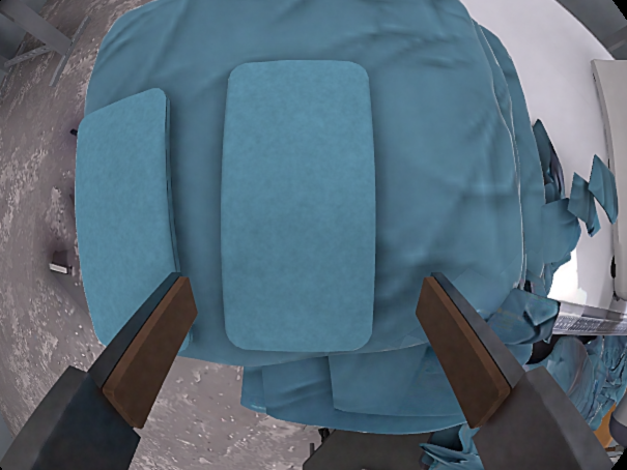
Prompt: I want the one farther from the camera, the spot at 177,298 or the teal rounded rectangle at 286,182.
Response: The teal rounded rectangle at 286,182, it's more distant.

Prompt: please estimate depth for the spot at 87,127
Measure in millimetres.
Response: It's 90 mm away.

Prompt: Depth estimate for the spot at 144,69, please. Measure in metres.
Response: I'd estimate 0.098 m.

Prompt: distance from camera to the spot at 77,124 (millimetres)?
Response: I'd estimate 872 mm.

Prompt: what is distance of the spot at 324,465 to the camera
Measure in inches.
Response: 24.7 in.

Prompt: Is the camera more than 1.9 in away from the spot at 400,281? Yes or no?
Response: yes

